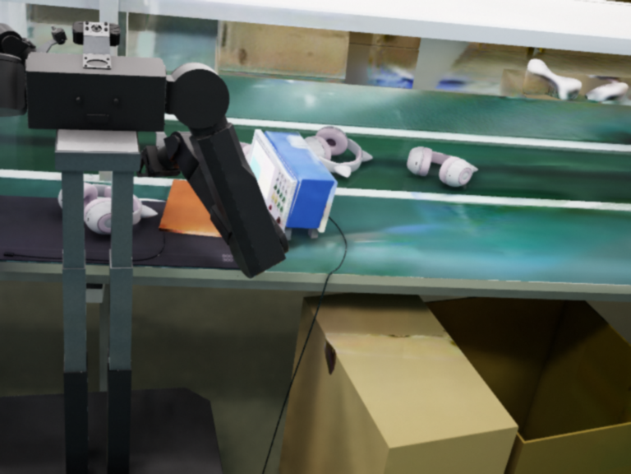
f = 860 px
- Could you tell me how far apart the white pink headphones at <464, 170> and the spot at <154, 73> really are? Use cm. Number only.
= 111
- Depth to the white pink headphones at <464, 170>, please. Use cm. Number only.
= 249
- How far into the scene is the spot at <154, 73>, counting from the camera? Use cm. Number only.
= 167
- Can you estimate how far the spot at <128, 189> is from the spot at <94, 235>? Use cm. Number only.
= 41
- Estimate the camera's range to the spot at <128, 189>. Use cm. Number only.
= 168
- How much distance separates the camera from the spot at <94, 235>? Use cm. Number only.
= 205
